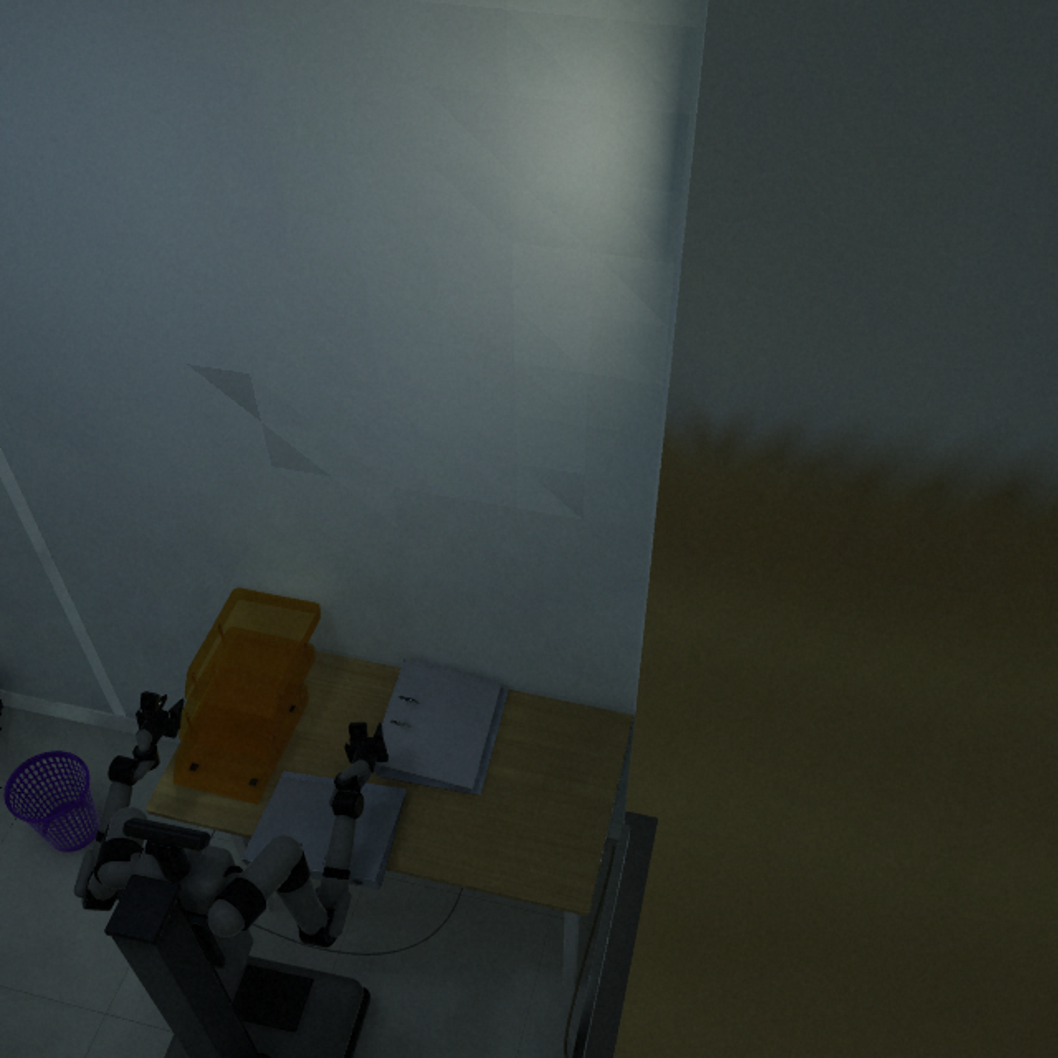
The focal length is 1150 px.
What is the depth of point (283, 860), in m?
2.487
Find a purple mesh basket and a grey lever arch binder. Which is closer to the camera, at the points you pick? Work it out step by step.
Purple mesh basket: at (55, 810), depth ≈ 379.6 cm
Grey lever arch binder: at (424, 749), depth ≈ 307.7 cm
Compare the depths: 307.7 < 379.6
Closer: grey lever arch binder
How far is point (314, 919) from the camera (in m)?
2.611
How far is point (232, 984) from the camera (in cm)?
322.8
